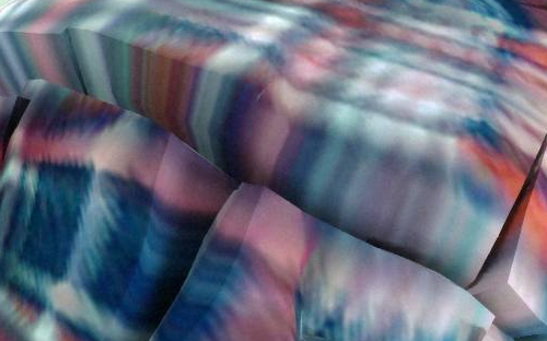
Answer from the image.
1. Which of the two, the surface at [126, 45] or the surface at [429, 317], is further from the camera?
The surface at [126, 45].
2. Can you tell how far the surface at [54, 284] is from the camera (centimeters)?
10 cm.
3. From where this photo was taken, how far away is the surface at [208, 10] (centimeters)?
12 cm.
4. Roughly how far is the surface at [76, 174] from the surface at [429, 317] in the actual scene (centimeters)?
6 cm.
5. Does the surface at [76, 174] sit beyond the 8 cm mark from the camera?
Yep.
